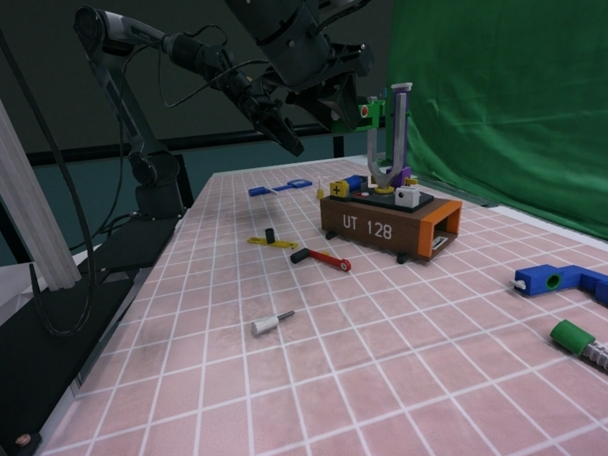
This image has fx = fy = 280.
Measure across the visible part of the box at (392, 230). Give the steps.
Physical size ~ 22.6 cm
Opposite edges: (321, 229), (458, 231)
Size in the image = sqrt((458 - 321)**2 + (231 - 229)**2) = 137 px
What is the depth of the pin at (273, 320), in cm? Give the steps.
Physical size ~ 5.2 cm
Opposite edges: (252, 329), (294, 312)
Size in the image = sqrt((294 - 252)**2 + (329 - 312)**2) = 45 px
Distance from the camera = focal length * physical size / size in the image = 280 * 5.2 / 45 = 32.4 cm
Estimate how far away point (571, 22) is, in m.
0.451
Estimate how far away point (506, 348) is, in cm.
26.0
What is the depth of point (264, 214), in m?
0.671
